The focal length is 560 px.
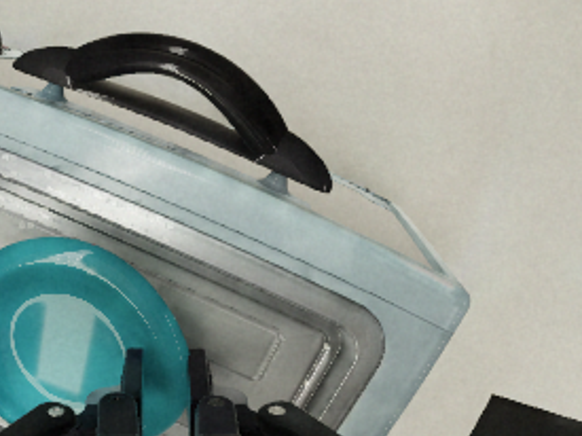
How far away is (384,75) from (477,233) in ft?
0.438

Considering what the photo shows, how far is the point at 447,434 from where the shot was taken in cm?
44.5

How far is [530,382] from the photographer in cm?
43.3

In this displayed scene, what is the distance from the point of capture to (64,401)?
21.2 cm

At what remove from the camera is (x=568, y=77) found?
38.1 centimetres

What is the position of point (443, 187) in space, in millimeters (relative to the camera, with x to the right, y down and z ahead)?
(112, -25, 401)

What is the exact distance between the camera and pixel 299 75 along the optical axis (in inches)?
15.17

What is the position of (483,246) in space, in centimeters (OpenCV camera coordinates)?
(14.8, 1.7, 40.9)

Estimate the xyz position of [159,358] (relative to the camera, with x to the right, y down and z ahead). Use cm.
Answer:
(-4.7, 5.1, 19.3)

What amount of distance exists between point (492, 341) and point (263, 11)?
0.303 meters

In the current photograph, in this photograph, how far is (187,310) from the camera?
0.215 meters

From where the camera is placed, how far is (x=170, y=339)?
191 millimetres

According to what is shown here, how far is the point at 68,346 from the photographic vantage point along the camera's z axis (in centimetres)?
20.4

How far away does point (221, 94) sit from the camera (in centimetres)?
19.8

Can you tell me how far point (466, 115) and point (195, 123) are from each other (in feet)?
0.813

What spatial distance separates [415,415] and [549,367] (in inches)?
4.88
